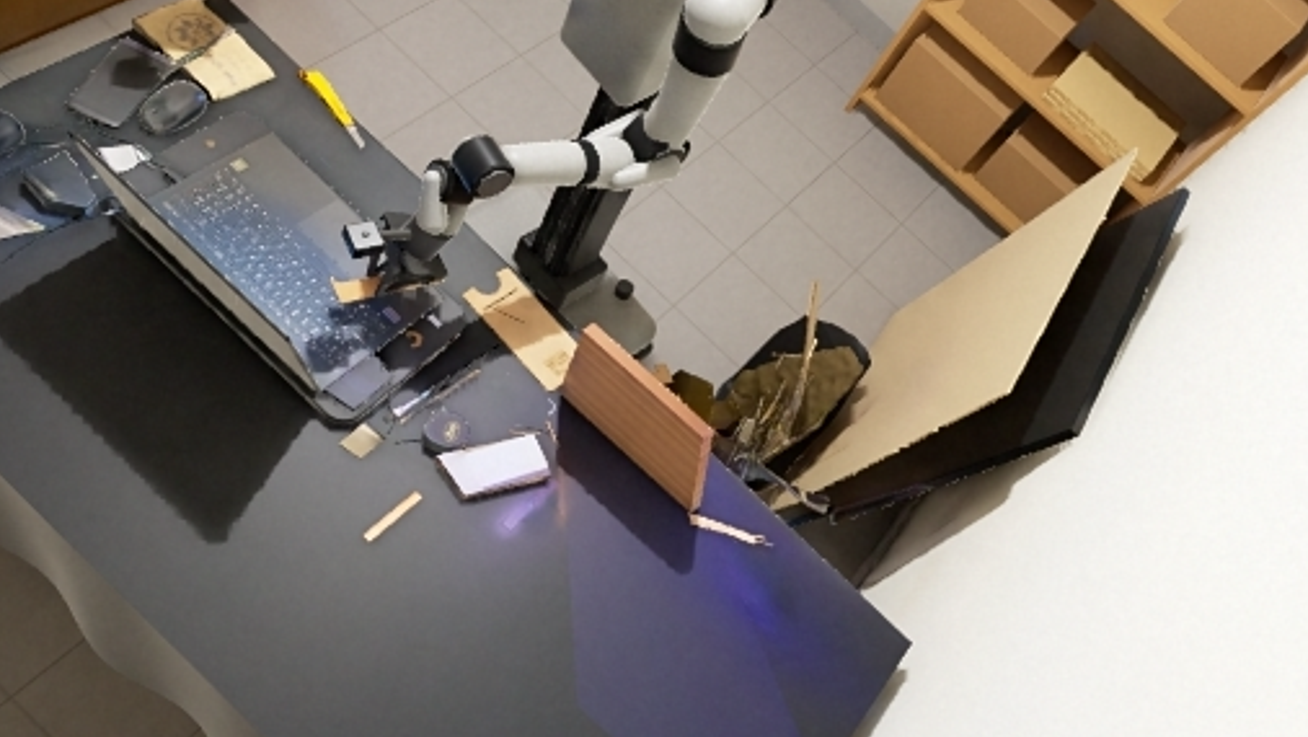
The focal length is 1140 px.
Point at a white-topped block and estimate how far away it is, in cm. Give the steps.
Location: (510, 464)
Edges: (447, 477), (542, 456)
Size in pixels = √((542 − 447)² + (477 − 456)²) = 97 px
Physical size ≈ 13.4 cm
Depth = focal length × physical size ÷ size in pixels = 1140 × 13.4 ÷ 97 = 157.5 cm
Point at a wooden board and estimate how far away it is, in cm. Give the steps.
Location: (626, 409)
Edges: (574, 354), (705, 474)
Size in pixels = √((705 − 574)² + (474 − 354)²) = 178 px
Physical size ≈ 24.9 cm
Depth = focal length × physical size ÷ size in pixels = 1140 × 24.9 ÷ 178 = 159.5 cm
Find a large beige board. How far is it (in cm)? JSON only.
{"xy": [1006, 285], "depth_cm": 235.0}
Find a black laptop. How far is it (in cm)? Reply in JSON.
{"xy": [280, 262], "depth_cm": 158.5}
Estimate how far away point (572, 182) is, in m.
1.559
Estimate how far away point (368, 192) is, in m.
1.733
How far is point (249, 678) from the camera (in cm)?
135.0
